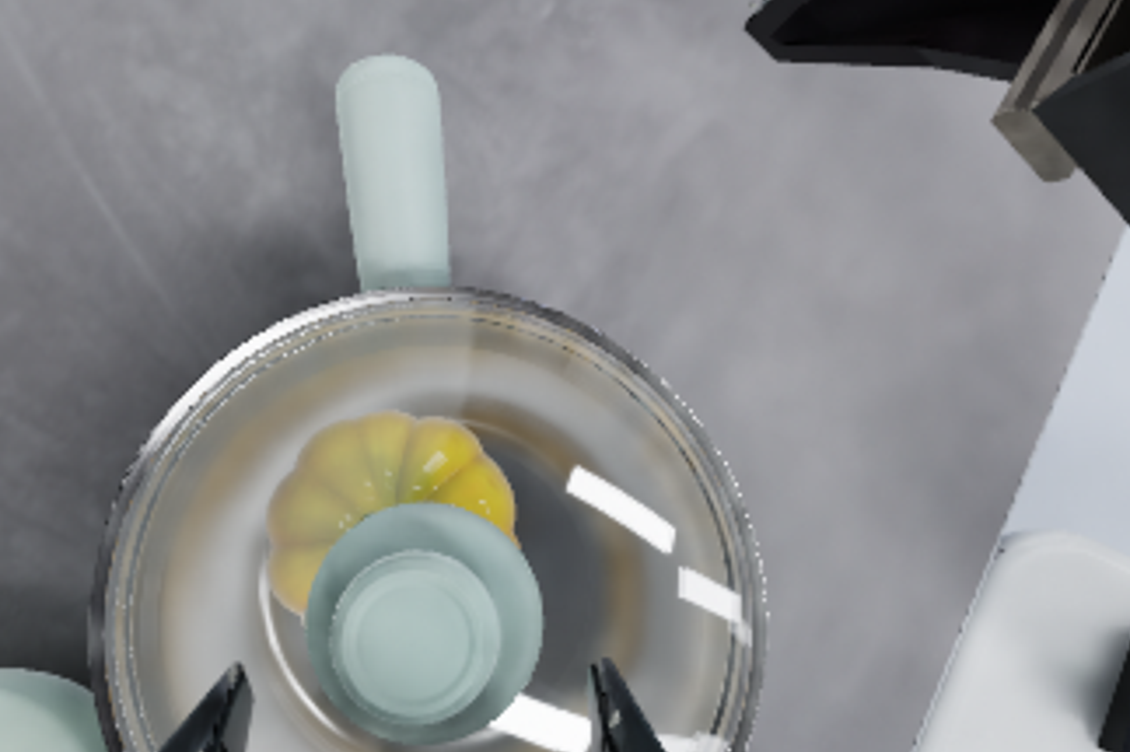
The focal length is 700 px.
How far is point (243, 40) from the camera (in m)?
0.283
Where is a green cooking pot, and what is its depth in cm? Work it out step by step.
Location: (383, 190)
Endpoints: (346, 176), (443, 168)
Size in pixels = sqrt((443 - 346)**2 + (176 - 168)**2) = 97 px
Real size ~ 2.9 cm
Depth = focal length * real size / size in pixels = 700 * 2.9 / 97 = 20.9 cm
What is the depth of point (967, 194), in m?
0.276
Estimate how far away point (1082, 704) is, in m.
0.252
